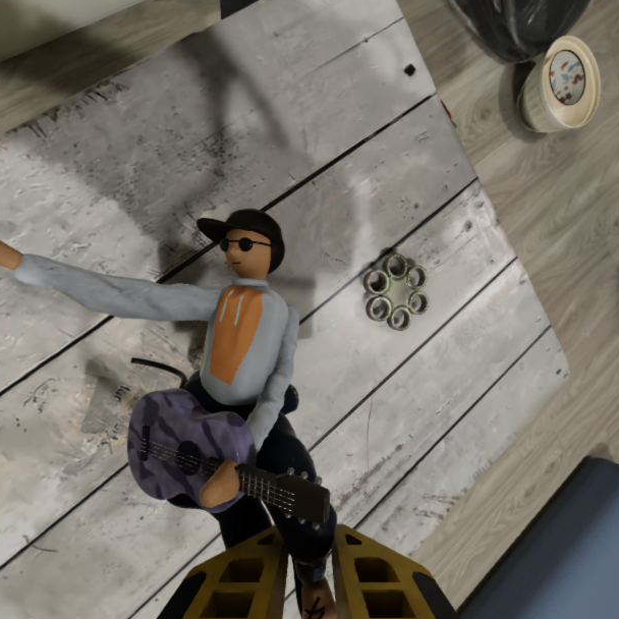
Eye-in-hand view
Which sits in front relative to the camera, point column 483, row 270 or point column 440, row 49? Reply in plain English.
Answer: Point column 483, row 270 is closer.
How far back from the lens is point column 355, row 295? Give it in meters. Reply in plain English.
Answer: Approximately 0.226 metres.
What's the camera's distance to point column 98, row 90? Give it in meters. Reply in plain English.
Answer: About 0.176 metres from the camera.
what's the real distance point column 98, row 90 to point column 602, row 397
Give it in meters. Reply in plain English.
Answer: I'd say 1.280 metres.
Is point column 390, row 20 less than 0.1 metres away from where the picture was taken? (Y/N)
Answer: N.
